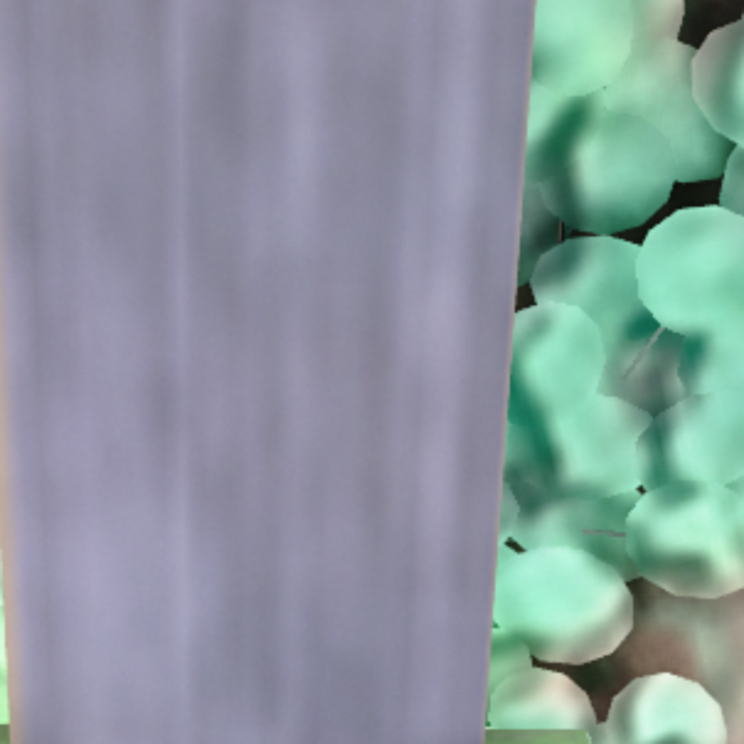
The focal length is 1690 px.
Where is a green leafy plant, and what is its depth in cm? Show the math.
Pixel: (681, 417)
Edges: (661, 586), (688, 209)
Apparent size = sqrt((688 - 661)^2 + (586 - 209)^2) = 378 px
True size ≈ 4.5 cm
Depth = focal length * true size / apparent size = 1690 * 4.5 / 378 = 20.1 cm
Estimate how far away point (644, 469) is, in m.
0.195
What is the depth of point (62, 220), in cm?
8.3
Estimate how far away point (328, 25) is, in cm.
8.0
